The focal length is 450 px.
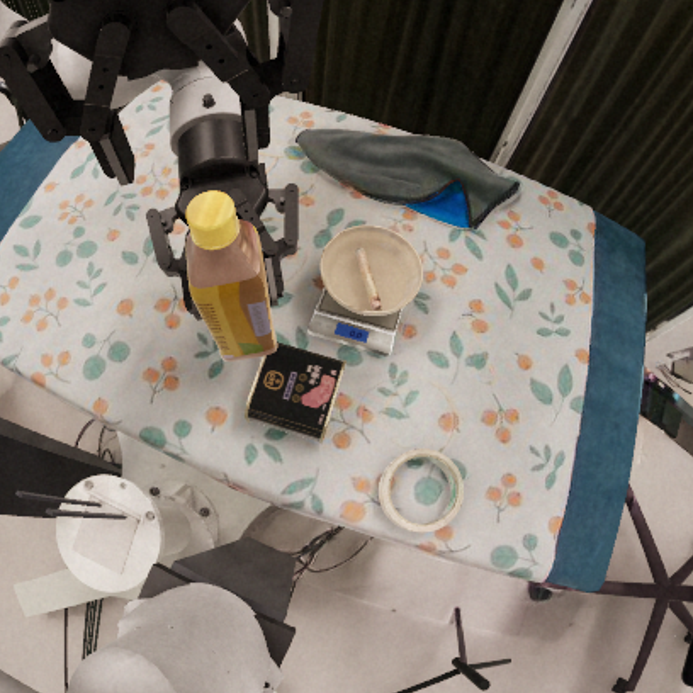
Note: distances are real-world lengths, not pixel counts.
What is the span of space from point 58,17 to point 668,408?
1787mm

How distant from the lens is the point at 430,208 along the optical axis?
0.641 m

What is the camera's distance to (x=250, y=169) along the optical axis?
0.375 metres

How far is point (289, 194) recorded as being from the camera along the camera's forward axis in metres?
0.375

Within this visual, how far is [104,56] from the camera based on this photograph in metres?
0.134

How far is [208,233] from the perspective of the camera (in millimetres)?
257

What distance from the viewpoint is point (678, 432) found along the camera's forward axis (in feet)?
4.342

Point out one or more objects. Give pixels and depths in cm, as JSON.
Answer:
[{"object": "bottle", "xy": [219, 282], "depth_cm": 29.6}, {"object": "black can", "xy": [286, 374], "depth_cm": 47.3}]

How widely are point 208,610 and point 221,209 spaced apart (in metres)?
0.345

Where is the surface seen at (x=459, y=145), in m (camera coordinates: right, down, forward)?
(0.186, -0.335, 0.685)

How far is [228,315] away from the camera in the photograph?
1.107 feet

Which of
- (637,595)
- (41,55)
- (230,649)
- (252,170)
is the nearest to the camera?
(41,55)

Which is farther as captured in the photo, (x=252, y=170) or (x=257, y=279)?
(x=252, y=170)

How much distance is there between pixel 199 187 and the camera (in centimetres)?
36.7

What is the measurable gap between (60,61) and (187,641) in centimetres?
49.9

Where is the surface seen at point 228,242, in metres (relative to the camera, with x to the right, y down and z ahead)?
(-0.074, -0.066, 0.273)

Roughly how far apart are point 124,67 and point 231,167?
0.215 meters

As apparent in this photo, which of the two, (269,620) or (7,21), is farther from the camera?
(269,620)
